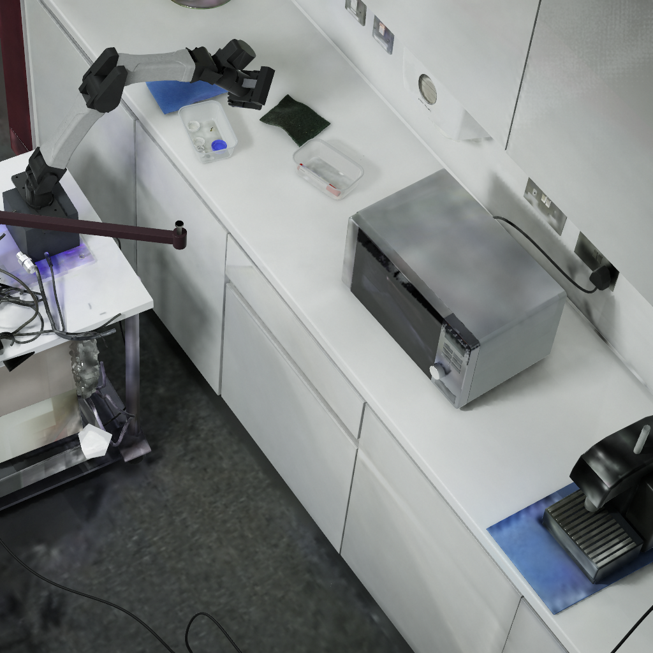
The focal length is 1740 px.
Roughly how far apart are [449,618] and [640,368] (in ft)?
2.488

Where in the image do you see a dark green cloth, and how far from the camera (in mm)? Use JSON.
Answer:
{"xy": [312, 124], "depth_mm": 4517}

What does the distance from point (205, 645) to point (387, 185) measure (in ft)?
4.277

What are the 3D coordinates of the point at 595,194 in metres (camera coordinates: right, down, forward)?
(0.530, -0.259, 3.429)

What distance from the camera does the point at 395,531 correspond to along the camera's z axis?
4.267 meters

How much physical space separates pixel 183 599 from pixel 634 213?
190.5cm

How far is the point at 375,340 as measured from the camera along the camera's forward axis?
13.534ft

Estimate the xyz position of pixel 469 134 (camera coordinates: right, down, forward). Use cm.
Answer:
(33.9, -45.7, 414.8)

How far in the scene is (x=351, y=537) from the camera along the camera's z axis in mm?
4533

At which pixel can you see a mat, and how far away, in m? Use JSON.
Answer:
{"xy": [551, 579], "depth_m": 3.768}

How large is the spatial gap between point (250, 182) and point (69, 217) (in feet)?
1.522

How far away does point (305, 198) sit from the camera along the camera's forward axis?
14.353ft

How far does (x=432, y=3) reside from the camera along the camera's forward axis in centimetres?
364.7

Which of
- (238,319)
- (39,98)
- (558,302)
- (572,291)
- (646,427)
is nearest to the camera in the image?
(646,427)

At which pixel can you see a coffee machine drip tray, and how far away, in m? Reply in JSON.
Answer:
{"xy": [612, 565], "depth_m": 3.746}

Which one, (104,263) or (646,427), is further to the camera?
(104,263)

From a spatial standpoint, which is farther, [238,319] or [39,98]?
[39,98]

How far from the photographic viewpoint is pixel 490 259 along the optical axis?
396.9 cm

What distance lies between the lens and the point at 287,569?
4.759m

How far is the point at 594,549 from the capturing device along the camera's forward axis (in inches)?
147.22

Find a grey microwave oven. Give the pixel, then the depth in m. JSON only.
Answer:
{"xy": [497, 310], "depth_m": 3.883}

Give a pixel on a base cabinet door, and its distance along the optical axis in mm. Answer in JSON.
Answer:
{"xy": [312, 454], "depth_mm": 4519}

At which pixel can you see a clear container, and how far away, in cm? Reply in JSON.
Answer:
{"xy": [347, 172], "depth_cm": 442.4}
